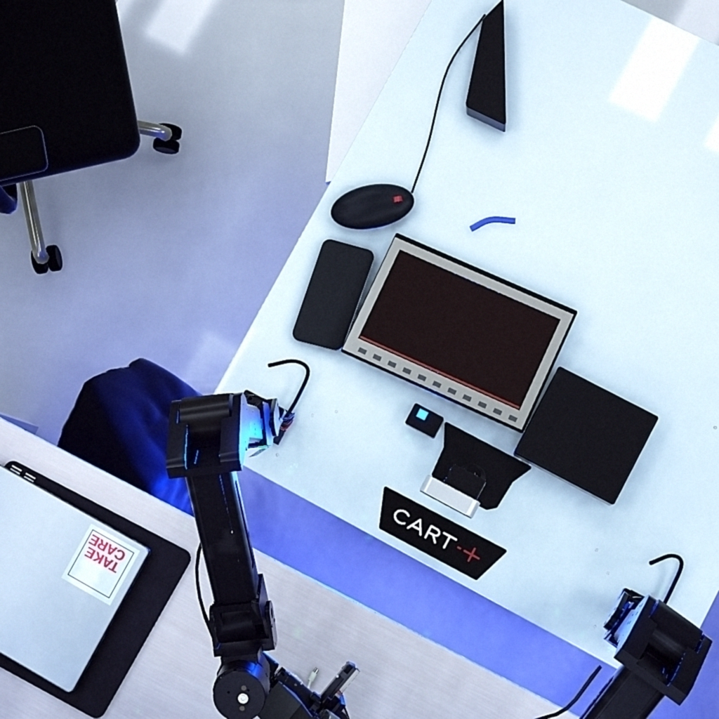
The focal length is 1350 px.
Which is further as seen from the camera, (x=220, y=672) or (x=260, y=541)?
(x=260, y=541)

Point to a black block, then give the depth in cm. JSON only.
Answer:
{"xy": [489, 81], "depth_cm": 203.5}

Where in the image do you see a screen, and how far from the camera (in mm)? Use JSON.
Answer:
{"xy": [450, 328], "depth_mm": 1979}

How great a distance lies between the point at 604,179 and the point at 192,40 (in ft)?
3.86

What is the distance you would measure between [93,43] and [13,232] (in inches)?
22.87

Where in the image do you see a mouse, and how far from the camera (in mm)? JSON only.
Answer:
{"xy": [353, 208], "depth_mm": 2022}

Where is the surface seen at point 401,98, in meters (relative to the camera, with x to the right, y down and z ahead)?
(0.064, -0.401, 2.085)

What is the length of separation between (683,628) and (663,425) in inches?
20.47

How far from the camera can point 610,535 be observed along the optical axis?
1.96 m

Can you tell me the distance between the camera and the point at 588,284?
6.611ft

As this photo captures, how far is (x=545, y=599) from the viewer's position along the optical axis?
1949mm

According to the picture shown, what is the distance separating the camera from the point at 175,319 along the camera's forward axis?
109.39 inches

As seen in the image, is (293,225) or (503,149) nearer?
(503,149)

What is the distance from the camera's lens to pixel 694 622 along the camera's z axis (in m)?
1.93

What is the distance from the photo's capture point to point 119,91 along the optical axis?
7.858 ft

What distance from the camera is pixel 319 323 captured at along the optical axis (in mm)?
2024

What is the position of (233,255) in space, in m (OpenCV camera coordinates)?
(-0.260, -0.213, 2.789)

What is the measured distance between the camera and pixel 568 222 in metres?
2.03

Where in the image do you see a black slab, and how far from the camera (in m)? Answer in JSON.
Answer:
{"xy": [323, 308], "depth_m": 2.027}

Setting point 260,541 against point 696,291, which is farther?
point 260,541

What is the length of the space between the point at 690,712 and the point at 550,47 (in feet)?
4.25
